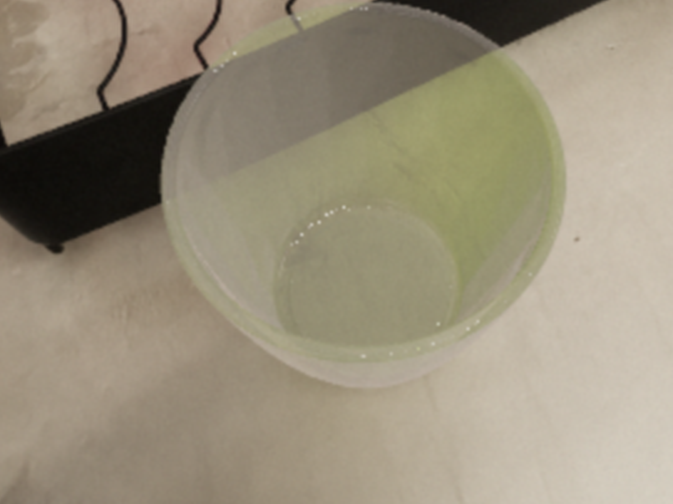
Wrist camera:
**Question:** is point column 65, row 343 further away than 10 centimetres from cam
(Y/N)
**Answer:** Y

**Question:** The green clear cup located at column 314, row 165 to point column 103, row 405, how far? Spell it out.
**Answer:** Ten centimetres

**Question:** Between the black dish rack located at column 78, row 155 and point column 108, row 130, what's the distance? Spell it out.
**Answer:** One centimetre

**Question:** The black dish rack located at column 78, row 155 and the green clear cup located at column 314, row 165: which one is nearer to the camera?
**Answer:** The black dish rack

